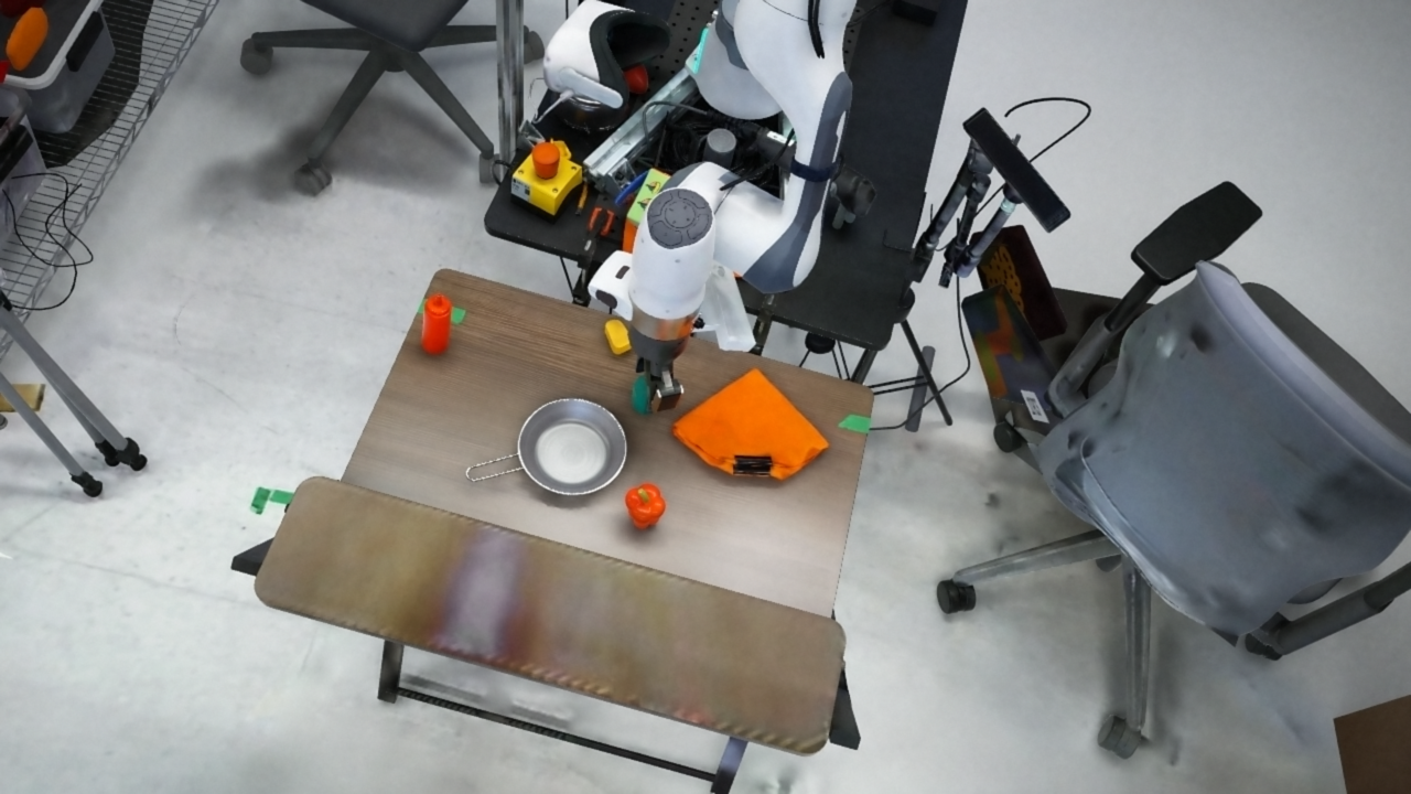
I'm curious how wide the orange folded cloth at (x=764, y=424) is. In centimeters, please. A rough figure will do. Say it as you would aloud.
fifteen centimetres

need width of the emergency stop button at (x=549, y=180)
In centimeters, please. A rough figure will do. Say it as you would aloud.
ten centimetres

how far away is the silver metal pan at (x=591, y=442) from the camera in this shot
In centimeters, please. A rough figure will do. Say it as you would aloud.
one hundred fifty-one centimetres

which of the office chair at (x=1284, y=425) and the white headset at (x=621, y=32) does the camera see from farther away
the white headset

